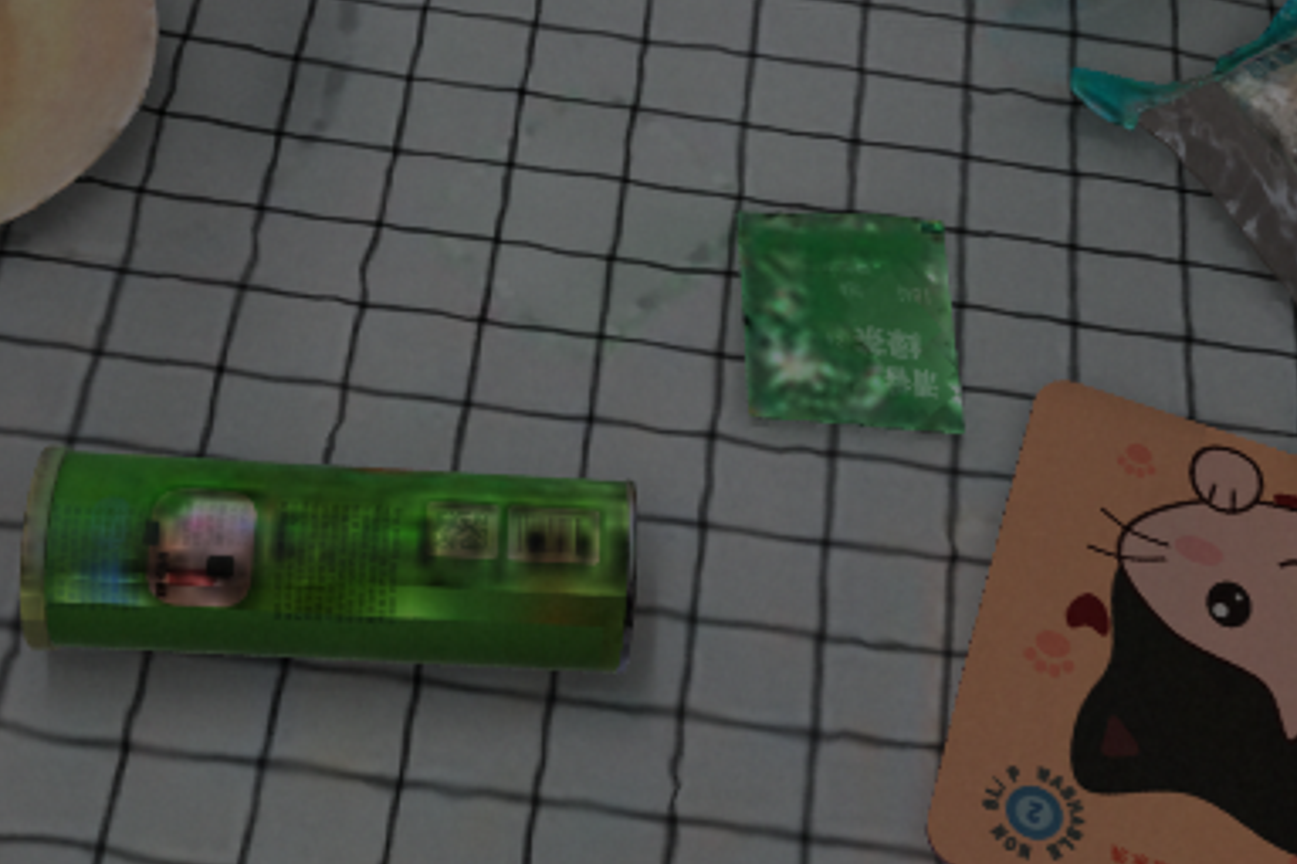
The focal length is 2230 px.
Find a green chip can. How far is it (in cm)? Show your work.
Pixel: (394, 574)
Opposite edges: (47, 547), (636, 577)
Apparent span = √((636 − 47)² + (577 − 547)²) = 590 px
Real span ≈ 19.7 cm
Depth = focal length × real span ÷ apparent span = 2230 × 19.7 ÷ 590 = 74.5 cm
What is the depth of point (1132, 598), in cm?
84.5
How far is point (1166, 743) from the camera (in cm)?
81.5
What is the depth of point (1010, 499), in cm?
86.2
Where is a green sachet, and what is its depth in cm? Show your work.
Pixel: (848, 306)
Opposite edges: (745, 321), (950, 321)
Apparent span = 950 − 745 = 205 px
Real span ≈ 8.4 cm
Depth = focal length × real span ÷ apparent span = 2230 × 8.4 ÷ 205 = 91.4 cm
